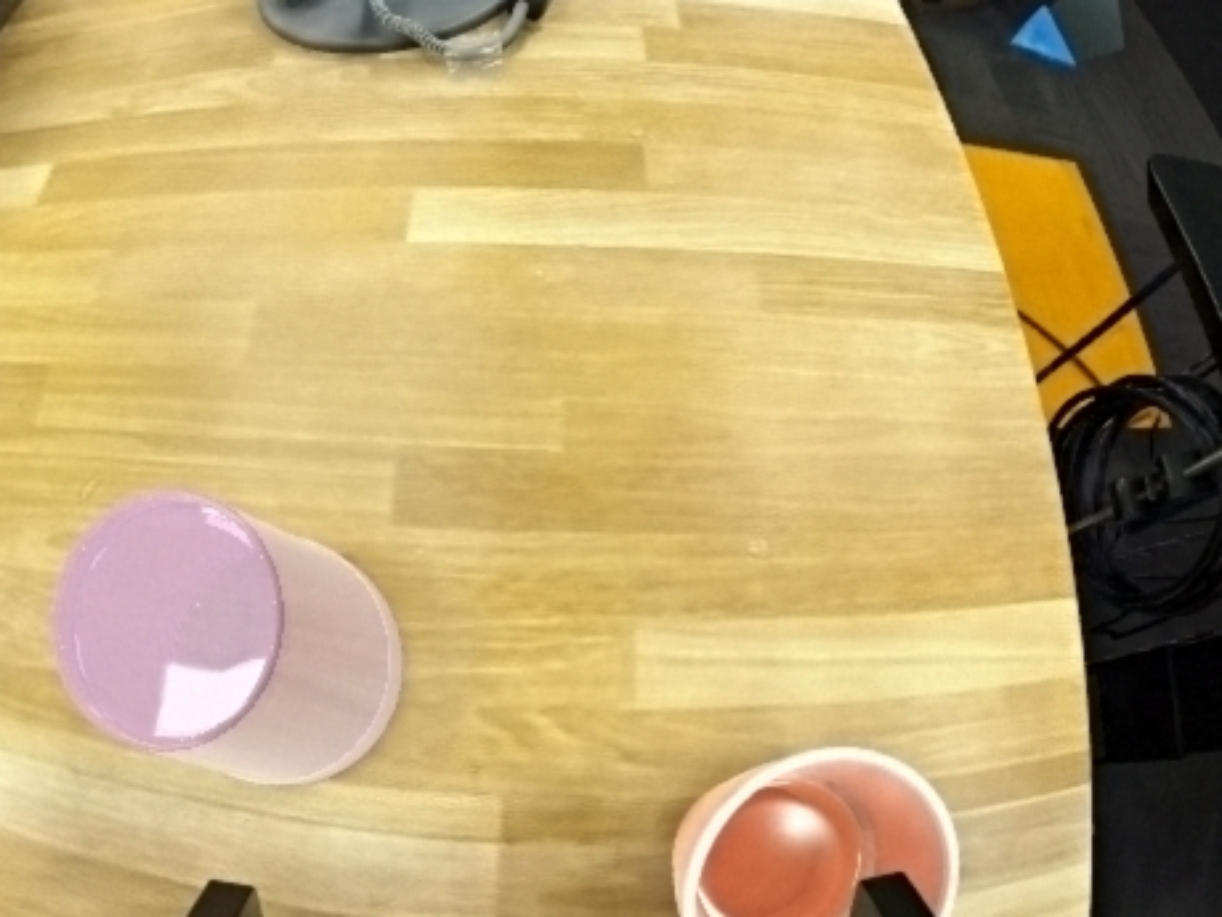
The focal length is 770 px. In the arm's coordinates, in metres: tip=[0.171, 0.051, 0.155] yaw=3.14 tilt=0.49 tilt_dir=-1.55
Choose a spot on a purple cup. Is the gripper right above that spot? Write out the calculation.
Purple cup: at (155, 652)
Going straight down, the gripper lands at: (550, 833)
Gap right in the image ≈ -0.079 m
Gap up in the image ≈ 0.040 m
Image right, in the arm's axes = (cos(yaw), sin(yaw)) = (cos(3.14), sin(3.14)) = (-1.000, 0.002)
Image up, in the arm's axes = (-sin(yaw), cos(yaw)) = (-0.002, -1.000)
Move = gap right * image right + gap up * image up = -0.079 * (-1.000, 0.002) + 0.040 * (-0.002, -1.000) = (0.079, -0.040) m
New position = tip + move = (0.171, 0.051) + (0.079, -0.040) = (0.250, 0.011) m
Distance to move = sqrt(0.079^2 + (-0.040)^2) = 0.089 m
Lined up (within 0.02 m)? 0.089 >= 0.02, so no
